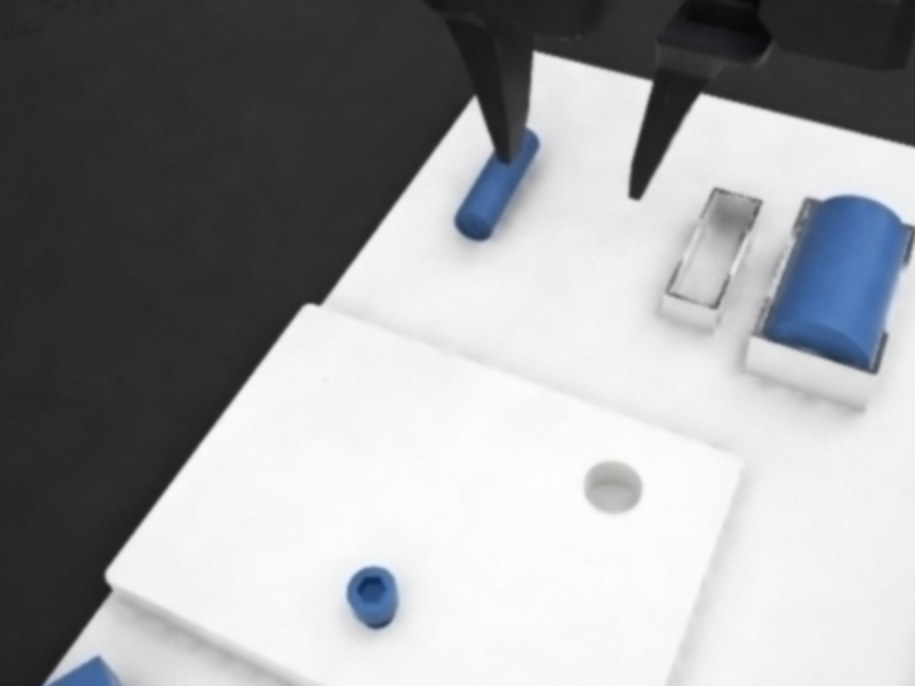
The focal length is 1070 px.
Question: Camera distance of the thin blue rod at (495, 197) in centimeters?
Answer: 38.5

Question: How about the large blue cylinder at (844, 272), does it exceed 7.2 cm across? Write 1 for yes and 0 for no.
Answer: 0

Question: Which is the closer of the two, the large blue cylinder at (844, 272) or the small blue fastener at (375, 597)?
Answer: small blue fastener

